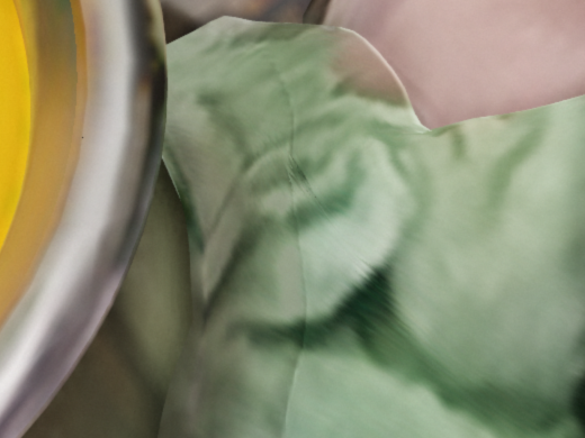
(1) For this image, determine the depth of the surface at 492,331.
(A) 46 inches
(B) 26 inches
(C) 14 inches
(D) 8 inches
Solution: (D) 8 inches
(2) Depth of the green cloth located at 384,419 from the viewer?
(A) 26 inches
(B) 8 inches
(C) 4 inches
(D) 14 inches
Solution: (B) 8 inches
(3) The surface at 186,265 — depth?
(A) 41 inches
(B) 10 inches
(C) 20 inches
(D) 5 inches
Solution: (B) 10 inches
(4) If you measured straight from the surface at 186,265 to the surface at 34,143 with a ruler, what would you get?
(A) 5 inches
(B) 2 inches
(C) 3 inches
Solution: (B) 2 inches
